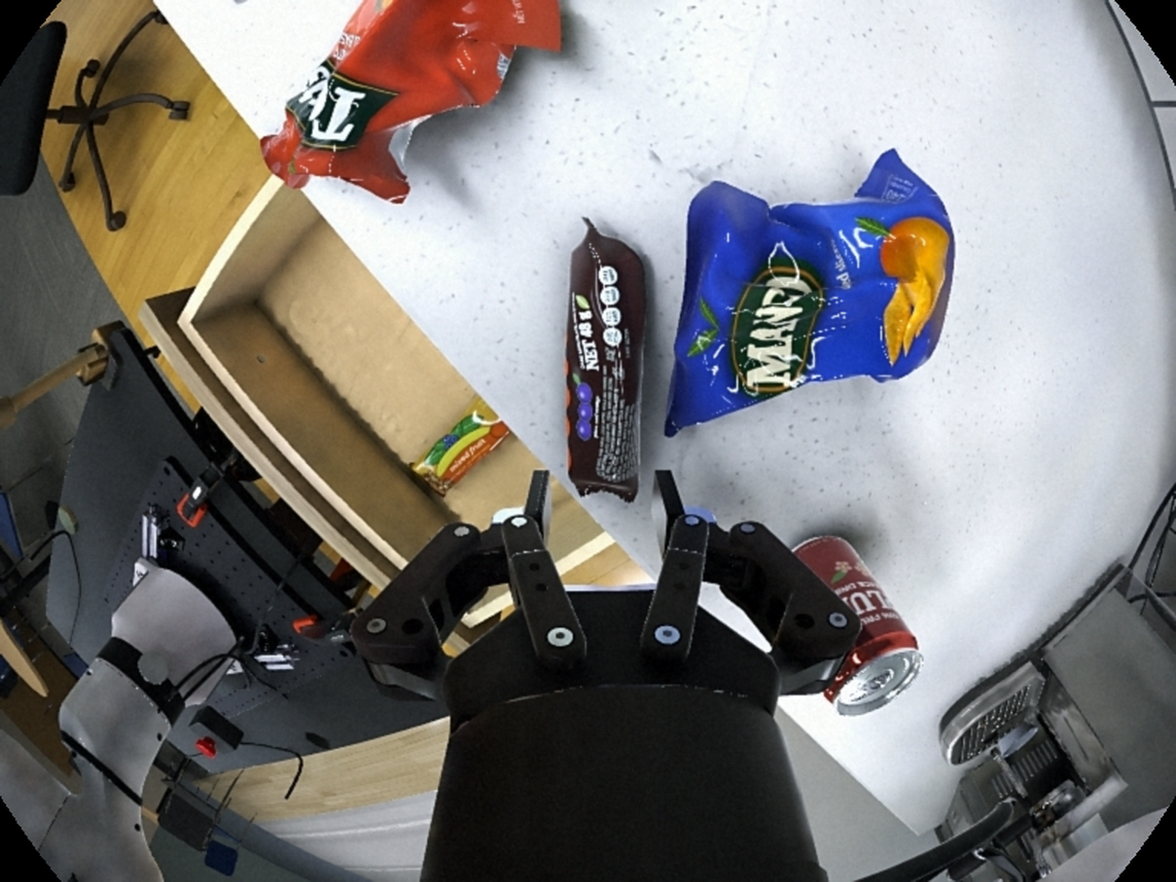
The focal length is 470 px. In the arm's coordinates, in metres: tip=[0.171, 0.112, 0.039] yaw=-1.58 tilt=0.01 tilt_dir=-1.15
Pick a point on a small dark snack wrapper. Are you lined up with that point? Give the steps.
Small dark snack wrapper: pixel (613, 282)
Where the gripper would land: (600, 468)
Error right in the image ≈ 0.004 m
Error up in the image ≈ 0.085 m
Image right, in the arm's axes = (cos(yaw), sin(yaw)) = (cos(-1.58), sin(-1.58)) = (-0.009, -1.000)
Image up, in the arm's axes = (-sin(yaw), cos(yaw)) = (1.000, -0.009)
Move = error right × image right + error up × image up = 0.004 × (-0.009, -1.000) + 0.085 × (1.000, -0.009) = (0.085, -0.005) m
Goal = tip + move = (0.171, 0.112) + (0.085, -0.005) = (0.256, 0.107) m
Distance to move = √(0.085² + (-0.005)²) = 0.085 m
Lined up (within 0.02 m)? 0.085 ≥ 0.02, so no
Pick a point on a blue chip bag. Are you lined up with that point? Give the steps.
Blue chip bag: pixel (761, 268)
Where the gripper would land: (600, 468)
Error right in the image ≈ 0.062 m
Error up in the image ≈ 0.095 m
Image right, in the arm's axes = (cos(yaw), sin(yaw)) = (cos(-1.58), sin(-1.58)) = (-0.009, -1.000)
Image up, in the arm's axes = (-sin(yaw), cos(yaw)) = (1.000, -0.009)
Move = error right × image right + error up × image up = 0.062 × (-0.009, -1.000) + 0.095 × (1.000, -0.009) = (0.094, -0.063) m
Goal = tip + move = (0.171, 0.112) + (0.094, -0.063) = (0.265, 0.049) m
Distance to move = √(0.094² + (-0.063)²) = 0.113 m
Lined up (within 0.02 m)? 0.113 ≥ 0.02, so no
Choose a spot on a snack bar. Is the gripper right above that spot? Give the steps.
Snack bar: pixel (447, 463)
Where the gripper would land: (600, 468)
Error right in the image ≈ -0.123 m
Error up in the image ≈ -0.076 m
Image right, in the arm's axes = (cos(yaw), sin(yaw)) = (cos(-1.58), sin(-1.58)) = (-0.009, -1.000)
Image up, in the arm's axes = (-sin(yaw), cos(yaw)) = (1.000, -0.009)
Move = error right × image right + error up × image up = -0.123 × (-0.009, -1.000) + (-0.076) × (1.000, -0.009) = (-0.075, 0.124) m
Goal = tip + move = (0.171, 0.112) + (-0.075, 0.124) = (0.096, 0.236) m
Distance to move = √((-0.075)² + 0.124²) = 0.145 m
Lined up (within 0.02 m)? 0.145 ≥ 0.02, so no
